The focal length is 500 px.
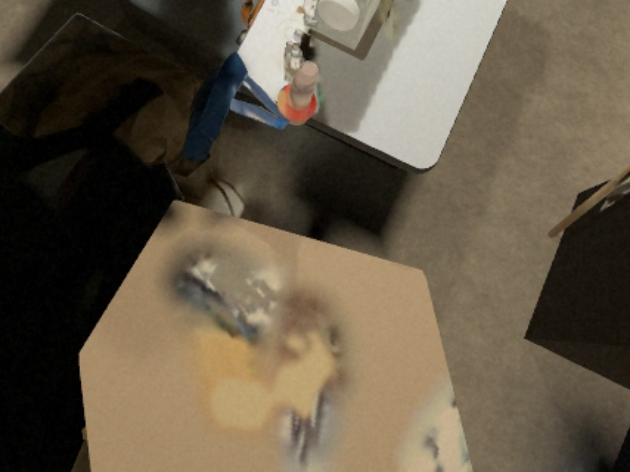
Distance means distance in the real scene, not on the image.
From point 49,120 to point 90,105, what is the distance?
0.135 metres

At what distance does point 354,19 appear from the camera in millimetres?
919

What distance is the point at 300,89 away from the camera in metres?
0.925

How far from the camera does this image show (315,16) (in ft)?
3.507

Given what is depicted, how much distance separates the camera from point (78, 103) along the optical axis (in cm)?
144.2

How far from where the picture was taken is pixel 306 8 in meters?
1.048

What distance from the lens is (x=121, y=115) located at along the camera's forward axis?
1429 mm

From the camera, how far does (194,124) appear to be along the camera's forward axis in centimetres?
111.8

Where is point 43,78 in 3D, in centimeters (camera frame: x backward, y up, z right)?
(-150.4, 47.0, -81.0)

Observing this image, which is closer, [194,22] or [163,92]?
[163,92]

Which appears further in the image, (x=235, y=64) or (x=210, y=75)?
(x=210, y=75)

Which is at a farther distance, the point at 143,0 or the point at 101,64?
the point at 143,0

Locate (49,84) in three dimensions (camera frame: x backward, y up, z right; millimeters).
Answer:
(-1492, 449, -786)

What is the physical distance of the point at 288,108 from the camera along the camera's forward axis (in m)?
1.013

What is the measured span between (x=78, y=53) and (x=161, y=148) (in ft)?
1.415

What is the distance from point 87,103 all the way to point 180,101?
257 mm

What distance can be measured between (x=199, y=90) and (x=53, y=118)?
0.564 m
